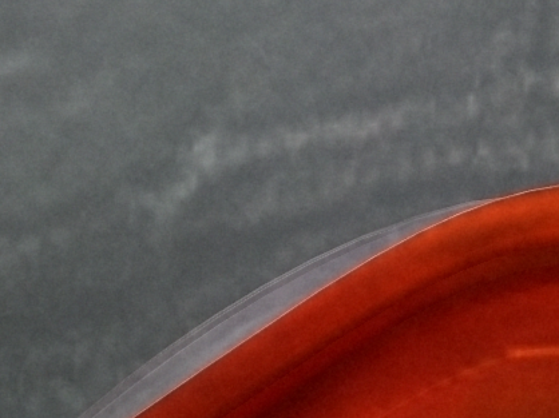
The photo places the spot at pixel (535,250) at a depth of 22.9 inches.
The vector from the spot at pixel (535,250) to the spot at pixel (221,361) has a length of 1.8 inches.
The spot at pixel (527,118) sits 25.7 inches from the camera.
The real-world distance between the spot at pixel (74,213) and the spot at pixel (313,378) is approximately 3.5 inches.
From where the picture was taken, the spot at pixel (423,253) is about 22.9 inches away.
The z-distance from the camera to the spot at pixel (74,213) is 25.9 inches.
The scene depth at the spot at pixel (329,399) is 22.9 inches.
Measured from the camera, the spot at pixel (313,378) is 22.9 inches away.
